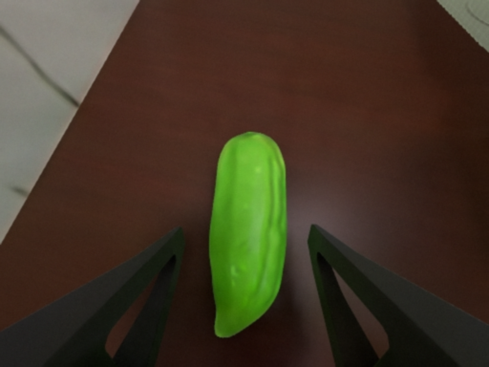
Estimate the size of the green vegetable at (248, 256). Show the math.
Real size ≈ 10.8 cm
Edges: (248, 131), (248, 325)
Size in pixels = 325 - 131 = 194 px
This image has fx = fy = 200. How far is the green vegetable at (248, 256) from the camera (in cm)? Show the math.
Depth = focal length · real size / size in pixels = 200 · 10.8 / 194 = 11.1 cm
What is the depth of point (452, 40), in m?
0.206
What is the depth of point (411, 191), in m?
0.161
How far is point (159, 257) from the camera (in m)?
0.084
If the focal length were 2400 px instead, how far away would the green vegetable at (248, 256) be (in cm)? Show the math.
Depth = focal length · real size / size in pixels = 2400 · 10.8 / 194 = 133.6 cm
